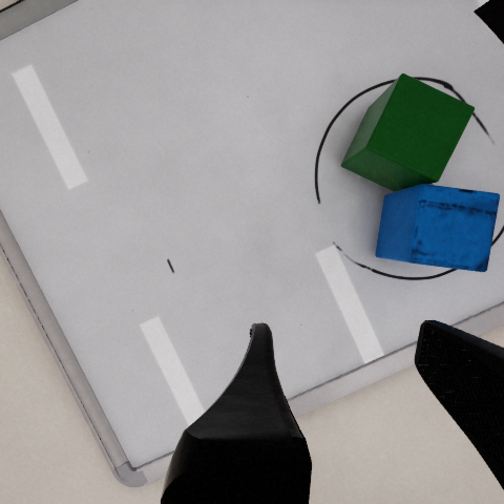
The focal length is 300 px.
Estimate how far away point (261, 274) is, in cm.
23.0
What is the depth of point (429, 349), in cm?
11.1
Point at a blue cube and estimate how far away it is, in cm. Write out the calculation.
Location: (437, 225)
Edge pixels: (432, 265), (442, 186)
Size in the image = √((442 − 432)² + (265 − 186)²) = 80 px
Actual size ≈ 4.7 cm
Distance = focal length × actual size / size in the image = 300 × 4.7 / 80 = 17.6 cm
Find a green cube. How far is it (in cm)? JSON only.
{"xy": [389, 132], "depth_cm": 17.5}
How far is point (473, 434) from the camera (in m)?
0.094
